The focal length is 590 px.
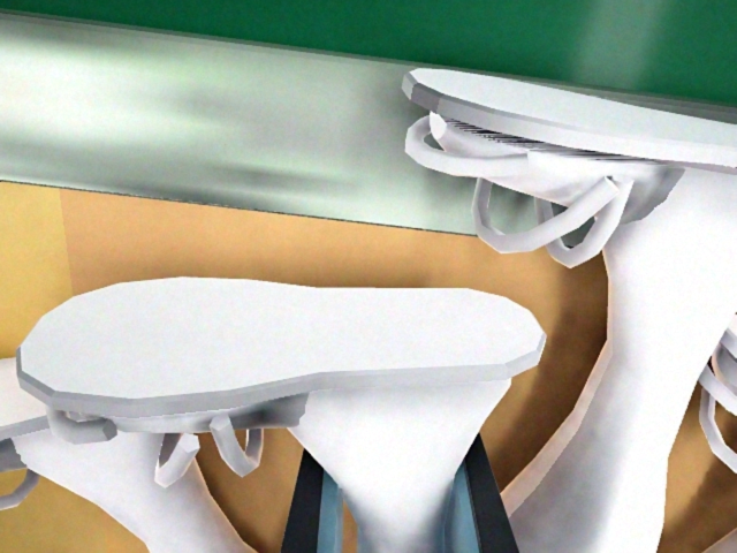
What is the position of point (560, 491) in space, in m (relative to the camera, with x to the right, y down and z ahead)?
(0.047, 0.052, 0.144)

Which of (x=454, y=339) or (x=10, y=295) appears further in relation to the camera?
(x=10, y=295)

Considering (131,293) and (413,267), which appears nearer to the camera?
(131,293)

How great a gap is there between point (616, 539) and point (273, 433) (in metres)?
0.093

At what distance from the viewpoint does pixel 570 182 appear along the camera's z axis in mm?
94

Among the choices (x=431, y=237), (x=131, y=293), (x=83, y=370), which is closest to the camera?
(x=83, y=370)

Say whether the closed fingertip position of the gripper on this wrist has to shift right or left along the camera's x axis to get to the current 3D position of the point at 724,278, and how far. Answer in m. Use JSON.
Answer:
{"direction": "right", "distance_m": 0.062}

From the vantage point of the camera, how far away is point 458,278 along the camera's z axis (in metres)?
0.144

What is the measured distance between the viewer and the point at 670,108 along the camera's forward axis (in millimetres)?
122

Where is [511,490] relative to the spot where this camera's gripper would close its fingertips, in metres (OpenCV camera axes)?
(0.034, 0.011, 0.022)

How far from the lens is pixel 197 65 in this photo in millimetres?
119

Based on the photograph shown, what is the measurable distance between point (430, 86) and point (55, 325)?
0.248ft

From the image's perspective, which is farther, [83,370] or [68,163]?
[68,163]

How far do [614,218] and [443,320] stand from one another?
34 mm

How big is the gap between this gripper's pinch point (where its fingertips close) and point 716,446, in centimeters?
7.7

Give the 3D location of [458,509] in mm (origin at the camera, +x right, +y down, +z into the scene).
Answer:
(18, 46, 116)

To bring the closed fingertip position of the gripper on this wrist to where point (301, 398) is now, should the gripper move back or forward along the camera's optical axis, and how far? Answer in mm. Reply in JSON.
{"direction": "back", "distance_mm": 39}

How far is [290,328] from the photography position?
105mm

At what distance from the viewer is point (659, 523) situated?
0.143 m

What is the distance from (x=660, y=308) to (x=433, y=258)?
1.96 inches

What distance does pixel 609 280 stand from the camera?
12.6 cm

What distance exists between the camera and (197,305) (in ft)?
0.363

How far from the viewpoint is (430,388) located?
0.333 feet

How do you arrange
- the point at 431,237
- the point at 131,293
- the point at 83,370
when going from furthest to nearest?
the point at 431,237, the point at 131,293, the point at 83,370

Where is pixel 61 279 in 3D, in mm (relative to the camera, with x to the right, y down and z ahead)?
(-76, 1, 145)

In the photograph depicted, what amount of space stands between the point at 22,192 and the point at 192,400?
8.0 cm

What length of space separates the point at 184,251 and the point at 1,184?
1.68 inches
